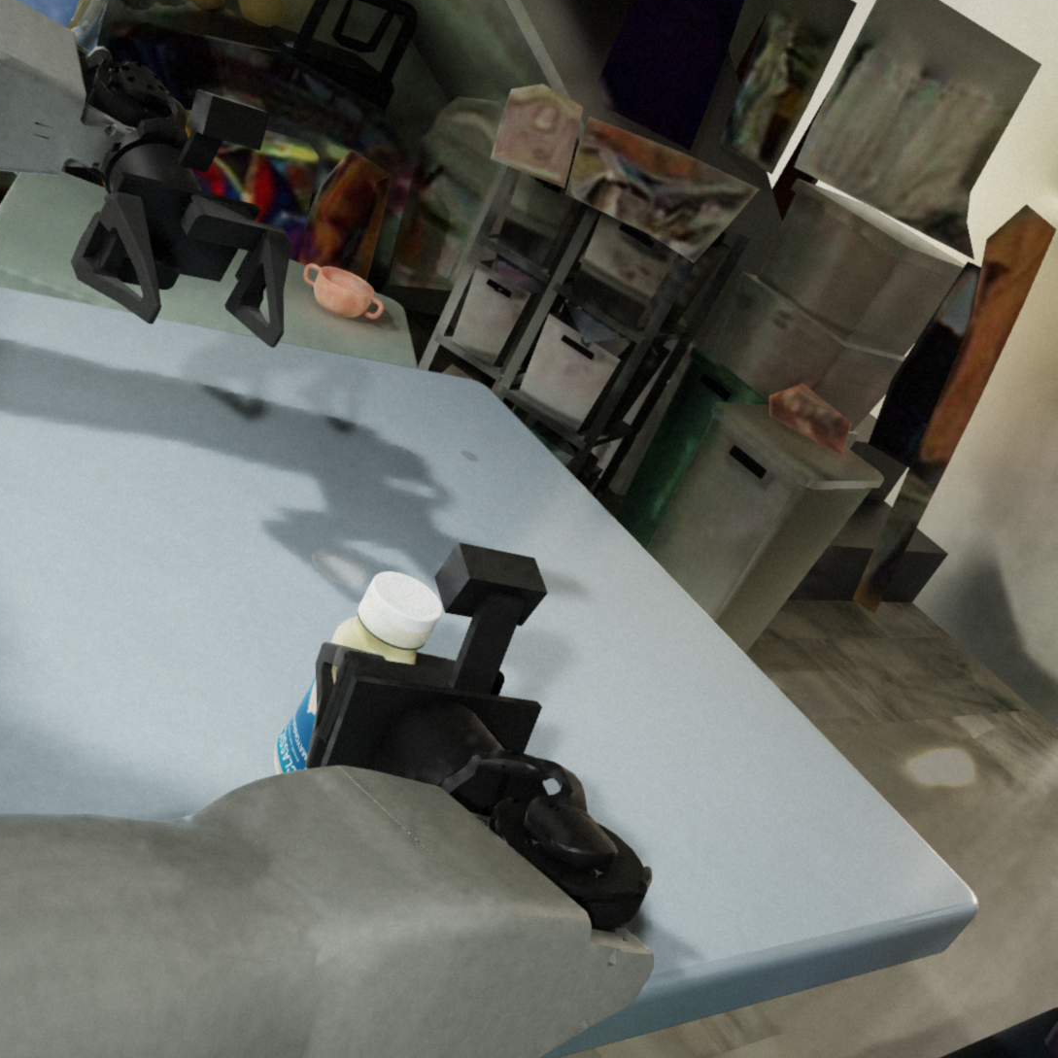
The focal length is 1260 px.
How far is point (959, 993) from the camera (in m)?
2.165
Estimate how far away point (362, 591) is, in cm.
94.6
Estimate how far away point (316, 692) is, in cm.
67.7
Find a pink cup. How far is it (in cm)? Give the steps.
Location: (338, 297)
Opposite edges: (303, 277), (383, 309)
Span in the image = sqrt((383 - 303)**2 + (309 - 277)**2) = 86 px
True span ~ 15.9 cm
Distance from the camera = focal length * true span / span in the image = 1260 * 15.9 / 86 = 233.0 cm
